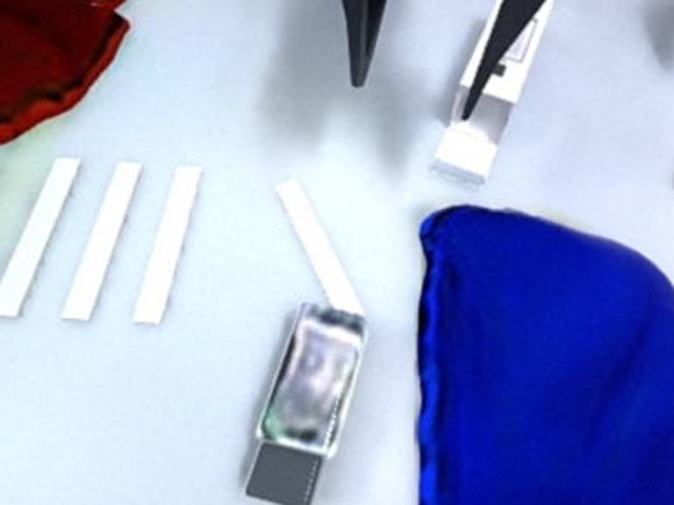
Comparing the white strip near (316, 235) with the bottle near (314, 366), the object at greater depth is the white strip.
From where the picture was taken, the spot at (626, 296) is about 21.6 cm away.
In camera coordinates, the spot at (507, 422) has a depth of 21.2 cm.
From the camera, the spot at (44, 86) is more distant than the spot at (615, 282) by 12.8 cm.
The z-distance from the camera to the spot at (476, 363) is 23.4 cm.
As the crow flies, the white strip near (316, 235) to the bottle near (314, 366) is 10.0 cm.
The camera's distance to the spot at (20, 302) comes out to 29.8 cm.
